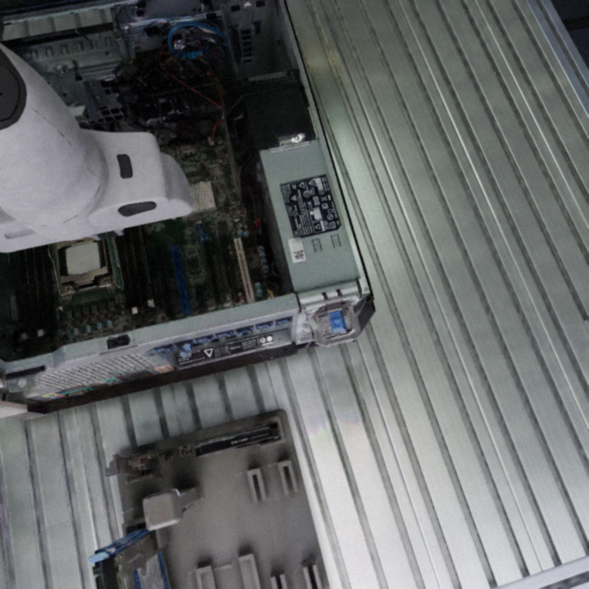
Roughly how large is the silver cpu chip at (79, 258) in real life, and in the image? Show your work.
True size ≈ 4.4 cm
Endpoints: (66, 260), (101, 256)
Size in the image = sqrt((101 - 66)^2 + (260 - 256)^2) = 35 px
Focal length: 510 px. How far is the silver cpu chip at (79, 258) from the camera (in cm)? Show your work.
Distance from the camera = focal length * true size / size in the image = 510 * 4.4 / 35 = 64.1 cm
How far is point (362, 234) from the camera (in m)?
0.700
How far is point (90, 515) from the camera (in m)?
0.591
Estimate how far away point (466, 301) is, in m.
0.674
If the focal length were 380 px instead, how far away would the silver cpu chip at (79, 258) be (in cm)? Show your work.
Distance from the camera = focal length * true size / size in the image = 380 * 4.4 / 35 = 47.8 cm
